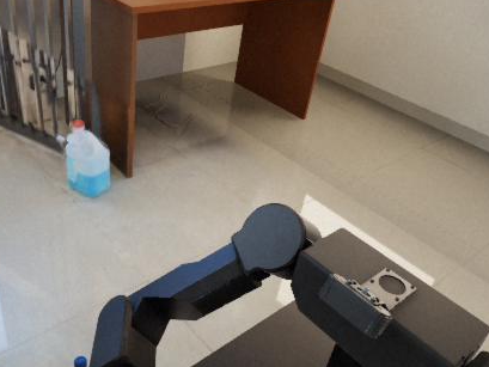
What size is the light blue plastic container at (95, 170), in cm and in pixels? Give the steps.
Actual size ≈ 29.7 cm
Edge pixels: (84, 126), (91, 197)
Size in the image = √((91 − 84)² + (197 − 126)²) = 71 px
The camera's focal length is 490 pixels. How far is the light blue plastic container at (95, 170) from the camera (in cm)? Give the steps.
Distance from the camera = focal length × actual size ÷ size in the image = 490 × 29.7 ÷ 71 = 205.0 cm
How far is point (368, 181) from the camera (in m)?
2.360
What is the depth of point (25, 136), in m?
2.280
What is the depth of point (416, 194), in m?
2.305
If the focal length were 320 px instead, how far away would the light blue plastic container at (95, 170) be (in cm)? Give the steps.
Distance from the camera = focal length × actual size ÷ size in the image = 320 × 29.7 ÷ 71 = 133.9 cm
